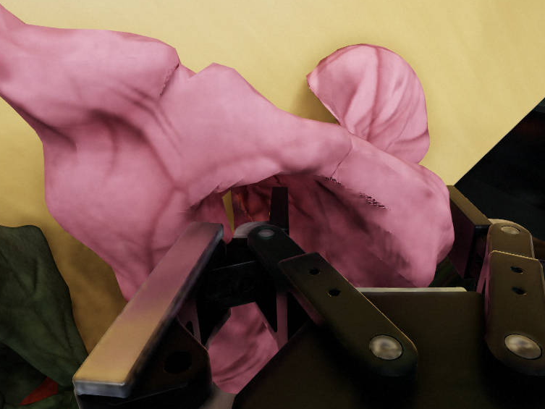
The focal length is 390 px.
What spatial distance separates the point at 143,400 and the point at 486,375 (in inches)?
2.48

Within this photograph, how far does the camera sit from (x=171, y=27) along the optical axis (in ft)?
0.649

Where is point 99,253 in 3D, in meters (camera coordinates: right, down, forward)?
(-0.059, 0.017, 0.136)

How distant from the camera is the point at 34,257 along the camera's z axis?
8.07 inches

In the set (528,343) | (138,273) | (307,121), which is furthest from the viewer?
(138,273)

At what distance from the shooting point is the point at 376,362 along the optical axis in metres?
0.068

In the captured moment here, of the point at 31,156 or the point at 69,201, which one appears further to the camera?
the point at 31,156

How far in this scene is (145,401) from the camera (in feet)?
0.228

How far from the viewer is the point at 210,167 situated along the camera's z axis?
11.6cm

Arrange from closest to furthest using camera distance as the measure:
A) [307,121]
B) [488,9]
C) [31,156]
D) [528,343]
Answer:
1. [528,343]
2. [307,121]
3. [31,156]
4. [488,9]

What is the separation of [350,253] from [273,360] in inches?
2.88

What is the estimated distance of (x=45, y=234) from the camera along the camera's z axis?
0.733 ft

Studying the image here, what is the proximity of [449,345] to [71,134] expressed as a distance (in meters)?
0.109

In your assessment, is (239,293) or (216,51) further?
(216,51)

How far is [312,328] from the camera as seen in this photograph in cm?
8.5

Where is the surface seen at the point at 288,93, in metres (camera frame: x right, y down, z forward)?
(0.010, -0.065, 0.226)

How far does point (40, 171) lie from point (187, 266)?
15.3 cm

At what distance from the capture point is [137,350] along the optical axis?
0.242 ft

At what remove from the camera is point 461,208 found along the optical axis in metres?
0.136

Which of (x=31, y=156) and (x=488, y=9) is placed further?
(x=488, y=9)

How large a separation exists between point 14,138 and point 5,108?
0.015 m

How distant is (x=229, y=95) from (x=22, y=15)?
5.42 inches

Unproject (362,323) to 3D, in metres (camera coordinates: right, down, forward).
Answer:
(0.018, 0.024, 0.076)
